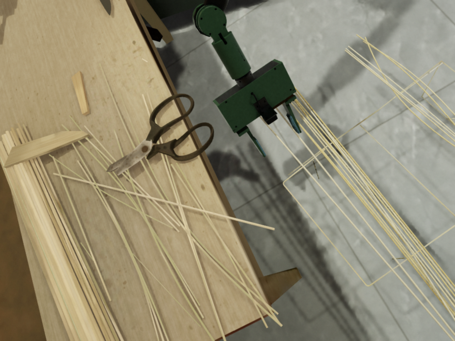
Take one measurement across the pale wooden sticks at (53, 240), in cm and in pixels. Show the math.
Actual size ~ 7.3 cm
Edge pixels: (34, 249), (73, 232)
Apparent size = sqrt((73 - 34)**2 + (249 - 232)**2) = 43 px
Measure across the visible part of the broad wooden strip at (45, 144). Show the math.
Actual size ~ 14.8 cm
Edge pixels: (7, 158), (82, 131)
Apparent size = sqrt((82 - 7)**2 + (158 - 131)**2) = 80 px
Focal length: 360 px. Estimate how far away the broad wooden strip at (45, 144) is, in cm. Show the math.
Distance = focal length * actual size / apparent size = 360 * 14.8 / 80 = 66.6 cm
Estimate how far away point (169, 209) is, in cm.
56.7
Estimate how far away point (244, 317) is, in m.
0.496
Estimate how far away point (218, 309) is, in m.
0.509
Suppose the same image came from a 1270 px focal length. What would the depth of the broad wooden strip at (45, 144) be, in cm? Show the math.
Distance = focal length * actual size / apparent size = 1270 * 14.8 / 80 = 234.9 cm
